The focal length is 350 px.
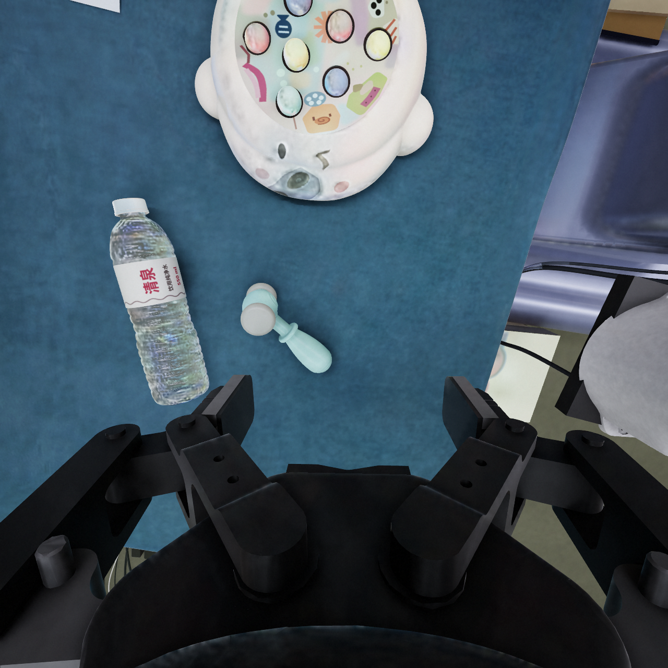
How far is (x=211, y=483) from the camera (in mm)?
73

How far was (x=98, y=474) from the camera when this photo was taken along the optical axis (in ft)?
0.273

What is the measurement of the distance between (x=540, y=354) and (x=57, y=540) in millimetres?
799

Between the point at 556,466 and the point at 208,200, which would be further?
the point at 208,200

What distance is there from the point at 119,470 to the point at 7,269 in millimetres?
470

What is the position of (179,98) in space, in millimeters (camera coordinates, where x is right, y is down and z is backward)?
(-159, -242, -355)

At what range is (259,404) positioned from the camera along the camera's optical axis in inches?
17.42

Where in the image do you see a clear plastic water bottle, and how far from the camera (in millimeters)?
(156, 284), 351 millimeters

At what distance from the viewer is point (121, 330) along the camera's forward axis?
42.2 cm

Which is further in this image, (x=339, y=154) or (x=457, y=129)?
(x=457, y=129)

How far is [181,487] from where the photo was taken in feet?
0.342

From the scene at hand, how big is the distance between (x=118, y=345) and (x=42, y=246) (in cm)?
13.8

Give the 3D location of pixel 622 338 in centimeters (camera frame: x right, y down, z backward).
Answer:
(30.0, 0.5, -36.0)

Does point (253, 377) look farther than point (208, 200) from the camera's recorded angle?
Yes

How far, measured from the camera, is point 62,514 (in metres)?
0.071

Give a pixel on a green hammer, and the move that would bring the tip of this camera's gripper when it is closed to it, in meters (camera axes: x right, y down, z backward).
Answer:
(255, 312), offset (-0.082, -0.046, -0.179)

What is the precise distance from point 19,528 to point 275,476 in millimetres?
50

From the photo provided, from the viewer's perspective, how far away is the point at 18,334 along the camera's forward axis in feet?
1.403

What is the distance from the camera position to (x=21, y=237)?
397 mm
